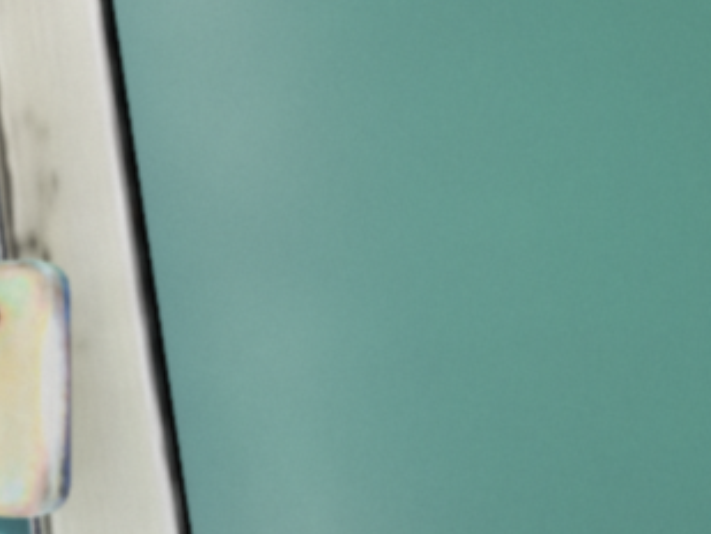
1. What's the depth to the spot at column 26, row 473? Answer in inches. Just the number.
6.0
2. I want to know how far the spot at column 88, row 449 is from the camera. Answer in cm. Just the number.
20.6
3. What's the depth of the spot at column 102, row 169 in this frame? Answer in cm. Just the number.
21.5
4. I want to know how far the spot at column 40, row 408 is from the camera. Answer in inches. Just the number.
6.0
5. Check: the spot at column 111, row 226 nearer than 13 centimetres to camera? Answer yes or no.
No.
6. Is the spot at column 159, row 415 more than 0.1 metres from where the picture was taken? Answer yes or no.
Yes.
